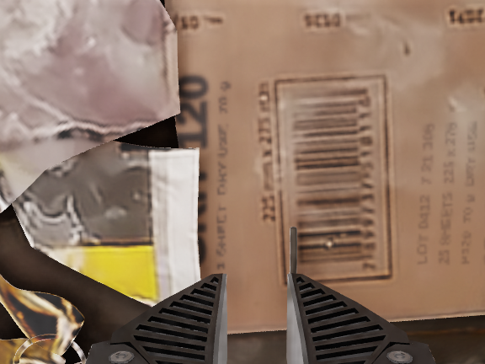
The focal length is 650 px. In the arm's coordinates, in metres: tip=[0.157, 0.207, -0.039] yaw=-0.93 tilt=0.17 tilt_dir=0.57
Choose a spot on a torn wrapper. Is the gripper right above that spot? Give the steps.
Torn wrapper: at (98, 209)
Where the gripper would land: (253, 282)
Gap right in the picture ≈ -0.055 m
Gap up in the picture ≈ 0.028 m
Picture right, in the arm's axes = (cos(yaw), sin(yaw)) = (cos(-0.93), sin(-0.93)) = (0.598, -0.802)
Picture up, in the arm's axes = (-sin(yaw), cos(yaw)) = (0.802, 0.598)
Move = gap right * picture right + gap up * picture up = -0.055 * (0.598, -0.802) + 0.028 * (0.802, 0.598) = (-0.010, 0.061) m
Target = tip + move = (0.157, 0.207) + (-0.010, 0.061) = (0.147, 0.268) m
Distance to move = sqrt((-0.010)^2 + 0.061^2) = 0.062 m
Lined up (within 0.02 m)? 0.062 >= 0.02, so no
